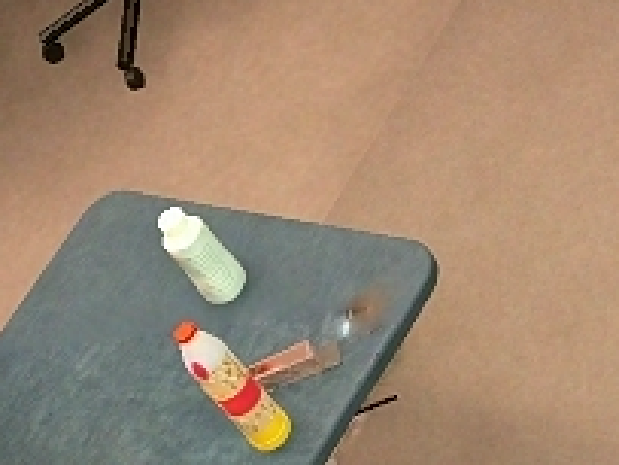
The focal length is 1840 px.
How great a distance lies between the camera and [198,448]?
8.028ft

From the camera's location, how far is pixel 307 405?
2399mm

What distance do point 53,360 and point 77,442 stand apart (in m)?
0.18

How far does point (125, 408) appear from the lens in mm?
2565

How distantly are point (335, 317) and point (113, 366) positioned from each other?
0.36 meters

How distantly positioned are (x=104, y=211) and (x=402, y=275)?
2.002 ft

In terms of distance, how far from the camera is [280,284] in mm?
2574

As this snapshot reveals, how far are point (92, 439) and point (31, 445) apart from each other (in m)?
0.11

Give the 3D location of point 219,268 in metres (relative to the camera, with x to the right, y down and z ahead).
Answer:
(-0.124, 0.051, 2.568)

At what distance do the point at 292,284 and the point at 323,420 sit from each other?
26.1 cm

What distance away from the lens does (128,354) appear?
2.64m

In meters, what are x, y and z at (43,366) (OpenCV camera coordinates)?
(-0.389, 0.196, 2.710)

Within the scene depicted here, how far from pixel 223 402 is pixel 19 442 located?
17.78 inches

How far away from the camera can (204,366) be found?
2257mm

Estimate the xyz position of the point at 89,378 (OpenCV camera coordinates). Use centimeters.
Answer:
(-31.4, 20.8, 264.4)

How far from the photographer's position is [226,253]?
2.58m

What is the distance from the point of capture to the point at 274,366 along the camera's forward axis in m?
2.44

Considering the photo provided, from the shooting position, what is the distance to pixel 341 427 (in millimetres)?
2367
